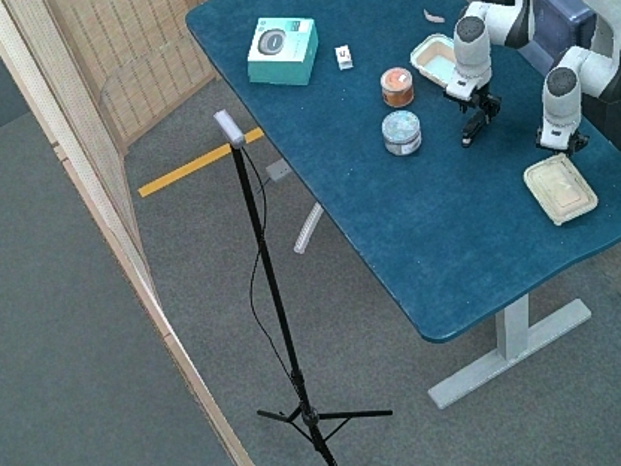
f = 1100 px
Seen from the camera, of the point at (294, 26) and the black stand near (229, 132) the further one is the point at (294, 26).
The point at (330, 417) has a depth from the camera of 10.1 feet.
The point at (548, 20) appears at a camera distance of 10.5 feet.
In camera coordinates, the point at (551, 84) has a depth of 8.4 feet.
The camera's distance to the point at (138, 32) comes out to 12.4 feet.
A straight line from the point at (330, 417) to the black stand near (229, 132) would be 4.2 feet long.
The straight-line distance between the point at (138, 32) and the point at (153, 286) is 2.9 feet.
A string stretched from the point at (548, 20) to the point at (294, 26) would measure 2.4 feet.
